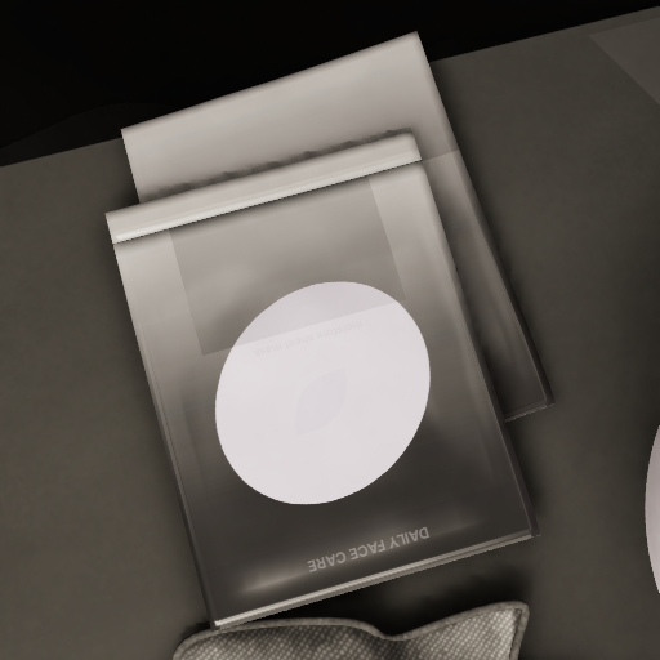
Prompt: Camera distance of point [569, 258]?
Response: approximately 0.418 m

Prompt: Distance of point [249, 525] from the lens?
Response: approximately 0.381 m

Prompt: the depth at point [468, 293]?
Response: approximately 0.407 m

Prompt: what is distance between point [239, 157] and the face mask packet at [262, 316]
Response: approximately 0.069 m

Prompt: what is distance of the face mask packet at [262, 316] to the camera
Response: approximately 0.396 m

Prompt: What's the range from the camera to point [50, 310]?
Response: approximately 0.413 m

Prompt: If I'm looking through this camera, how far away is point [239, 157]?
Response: approximately 0.417 m

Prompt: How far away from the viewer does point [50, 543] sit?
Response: approximately 0.394 m

